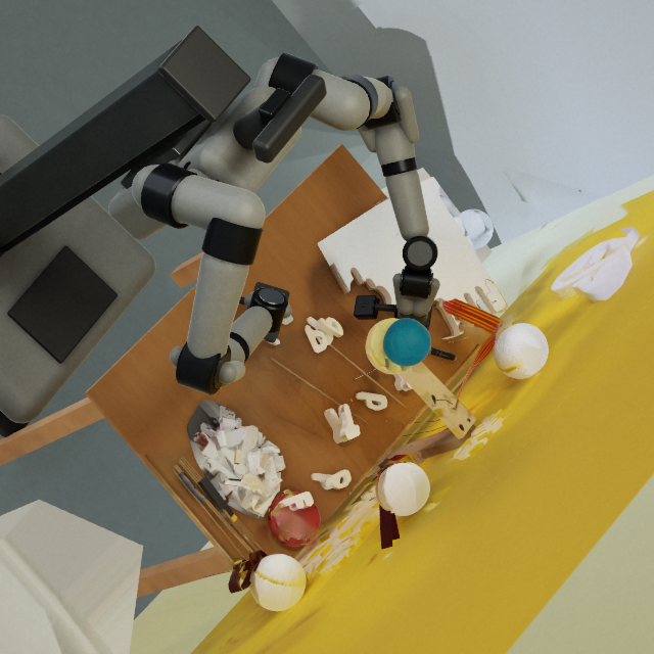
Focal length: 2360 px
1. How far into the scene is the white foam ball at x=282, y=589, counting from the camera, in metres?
approx. 4.11 m
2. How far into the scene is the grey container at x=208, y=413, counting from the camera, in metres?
approx. 4.32 m
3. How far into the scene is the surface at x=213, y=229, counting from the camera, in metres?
approx. 3.78 m
